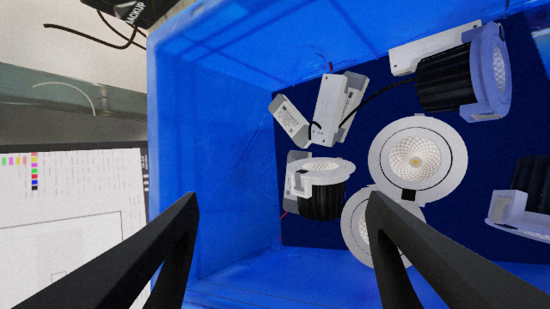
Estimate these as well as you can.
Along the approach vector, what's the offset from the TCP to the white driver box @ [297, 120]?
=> Approximately 11.2 in.
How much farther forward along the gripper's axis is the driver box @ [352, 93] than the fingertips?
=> The driver box @ [352, 93] is 10.3 in ahead.
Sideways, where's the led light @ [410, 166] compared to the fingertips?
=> 5.4 in right, more or less.
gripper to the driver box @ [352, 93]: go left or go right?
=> Should be right.
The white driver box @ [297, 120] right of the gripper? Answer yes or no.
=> Yes.
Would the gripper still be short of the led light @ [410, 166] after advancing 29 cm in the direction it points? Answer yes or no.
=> No.
